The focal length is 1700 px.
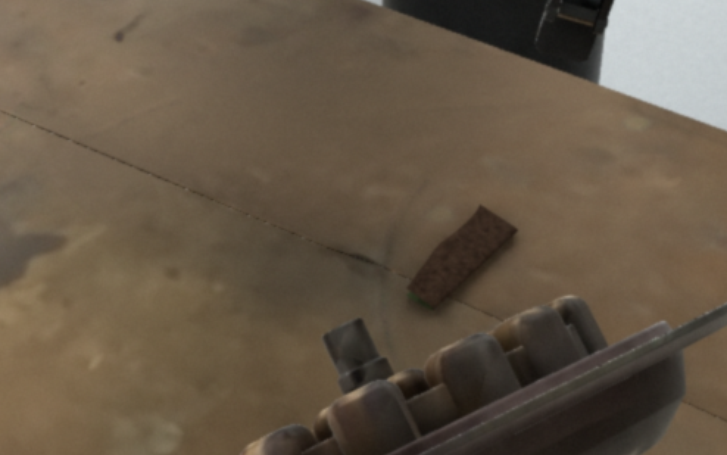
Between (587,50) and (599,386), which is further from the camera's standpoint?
(587,50)

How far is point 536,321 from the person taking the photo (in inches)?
18.58

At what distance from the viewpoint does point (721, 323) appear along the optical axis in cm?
46.9

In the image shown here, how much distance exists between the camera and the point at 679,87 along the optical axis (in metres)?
1.171

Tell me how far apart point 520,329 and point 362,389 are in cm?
4.9

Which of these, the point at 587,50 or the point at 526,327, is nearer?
the point at 526,327

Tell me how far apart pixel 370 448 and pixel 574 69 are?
546 millimetres

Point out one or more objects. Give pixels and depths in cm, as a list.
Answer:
- brown sandpaper strip [455, 271]: 70.1 cm

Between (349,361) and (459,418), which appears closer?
(459,418)

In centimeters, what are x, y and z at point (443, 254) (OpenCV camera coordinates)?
(3.3, 1.1, 70.6)

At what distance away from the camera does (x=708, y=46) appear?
1202 mm

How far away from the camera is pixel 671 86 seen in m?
1.173

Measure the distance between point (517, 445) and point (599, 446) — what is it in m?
0.028

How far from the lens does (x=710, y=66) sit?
1.186m

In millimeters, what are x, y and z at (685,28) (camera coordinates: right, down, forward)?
(229, -141, 1216)

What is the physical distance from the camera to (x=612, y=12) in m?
1.231

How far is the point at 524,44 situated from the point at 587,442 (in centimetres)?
50.7

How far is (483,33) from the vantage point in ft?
3.022
